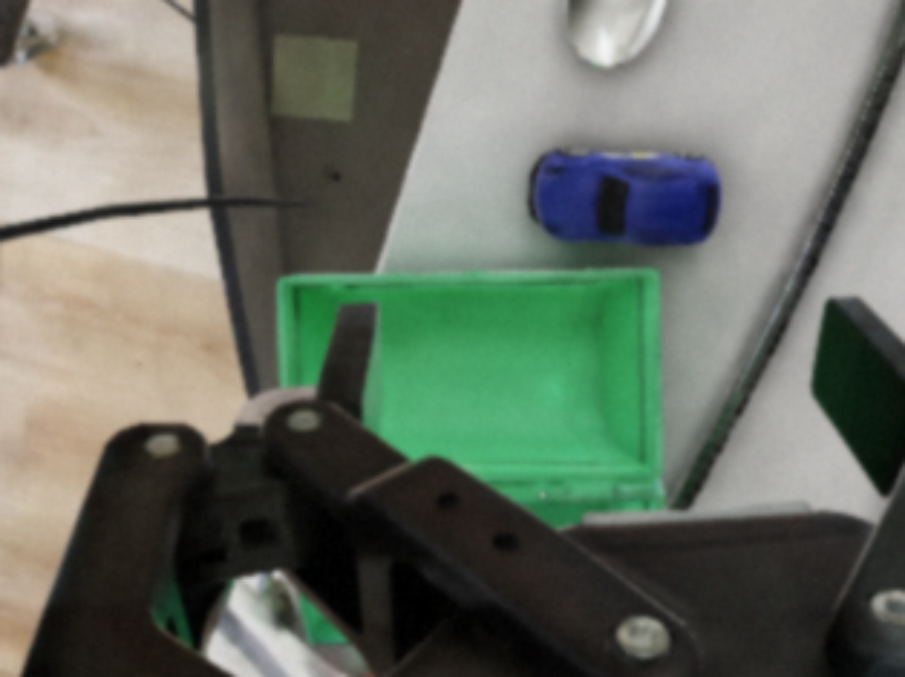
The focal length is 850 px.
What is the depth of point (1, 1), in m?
0.726
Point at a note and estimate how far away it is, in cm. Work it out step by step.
Position in the image: (309, 90)
Opposite edges: (310, 117), (316, 37)
Span in the image = sqrt((316 - 310)^2 + (117 - 37)^2) = 80 px
True span: about 4.9 cm
Distance from the camera = focal length * true span / span in the image = 850 * 4.9 / 80 = 52.1 cm
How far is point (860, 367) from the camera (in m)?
0.135
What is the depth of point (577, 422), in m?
0.327
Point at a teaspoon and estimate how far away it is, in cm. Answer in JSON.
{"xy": [600, 4], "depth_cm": 28.1}
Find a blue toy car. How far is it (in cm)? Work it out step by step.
Position in the image: (626, 185)
Opposite edges: (527, 193), (720, 202)
Span in the image = sqrt((720 - 527)^2 + (202 - 193)^2) = 193 px
True span: about 7.1 cm
Distance from the camera = focal length * true span / span in the image = 850 * 7.1 / 193 = 31.3 cm
